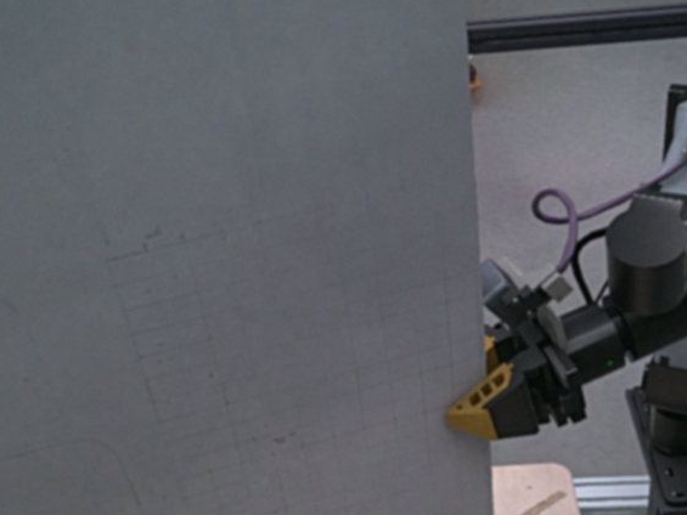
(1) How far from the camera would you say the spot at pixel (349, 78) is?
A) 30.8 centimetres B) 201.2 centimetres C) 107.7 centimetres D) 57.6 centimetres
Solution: D
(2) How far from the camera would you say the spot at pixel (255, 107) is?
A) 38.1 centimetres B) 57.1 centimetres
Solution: B
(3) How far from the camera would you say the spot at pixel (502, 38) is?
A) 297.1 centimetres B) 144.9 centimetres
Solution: B
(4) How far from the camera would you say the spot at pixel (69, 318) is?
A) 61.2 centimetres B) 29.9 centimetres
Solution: A
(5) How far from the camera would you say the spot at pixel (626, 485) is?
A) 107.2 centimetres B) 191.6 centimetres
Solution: B
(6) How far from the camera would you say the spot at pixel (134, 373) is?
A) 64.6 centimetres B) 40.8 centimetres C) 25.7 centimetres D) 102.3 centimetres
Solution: A
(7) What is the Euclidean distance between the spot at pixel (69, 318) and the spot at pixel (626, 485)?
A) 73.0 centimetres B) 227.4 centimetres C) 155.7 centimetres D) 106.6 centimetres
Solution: C
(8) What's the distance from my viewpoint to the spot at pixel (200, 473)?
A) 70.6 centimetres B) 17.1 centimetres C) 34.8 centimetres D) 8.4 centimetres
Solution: A
